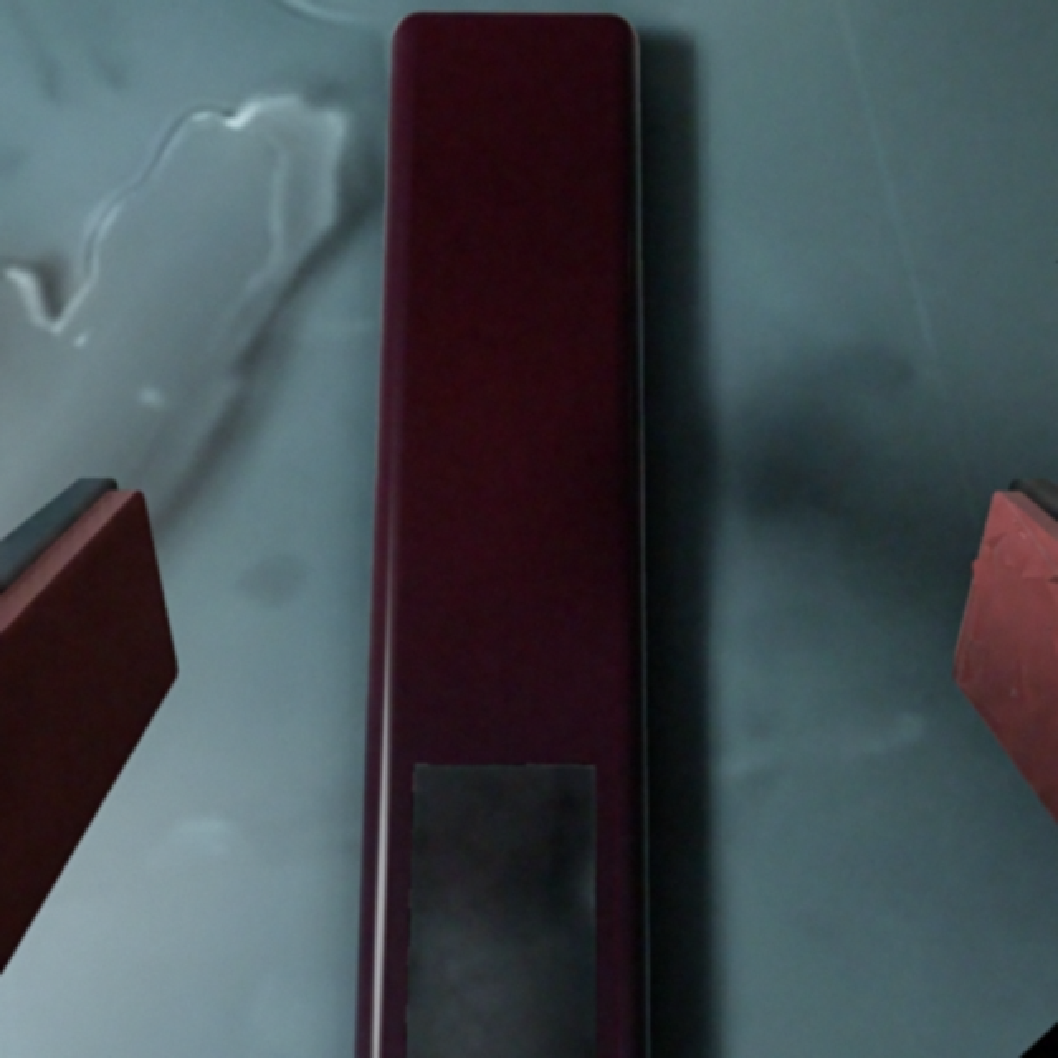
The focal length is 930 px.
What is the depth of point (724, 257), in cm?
18.1
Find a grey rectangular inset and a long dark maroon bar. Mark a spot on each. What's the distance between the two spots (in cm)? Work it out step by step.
Grey rectangular inset: at (480, 838), depth ≈ 14.5 cm
Long dark maroon bar: at (458, 607), depth ≈ 15.2 cm
Difference in the image plane ≈ 3.6 cm
Depth difference = 15.2 - 14.5 = 0.7 cm
Distance = √(difference in the image plane² + depth difference²) = √(3.6² + 0.7²) = 3.7 cm
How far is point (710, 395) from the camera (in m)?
0.177
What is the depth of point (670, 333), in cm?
17.9
